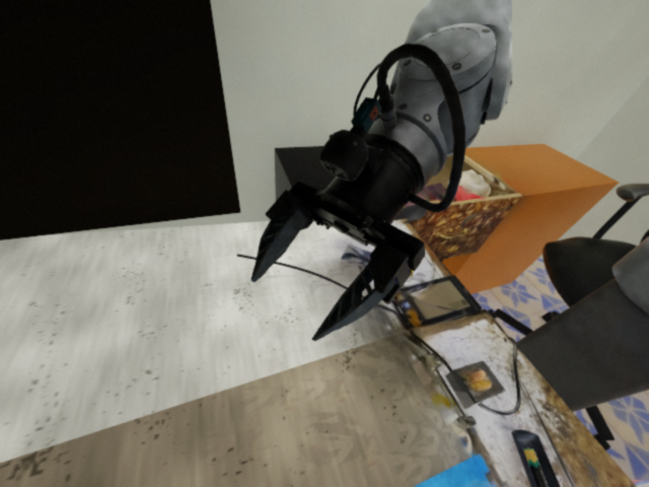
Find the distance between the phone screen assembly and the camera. about 42.9 cm
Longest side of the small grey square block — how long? about 5.8 cm
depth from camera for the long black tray about 30.6 cm
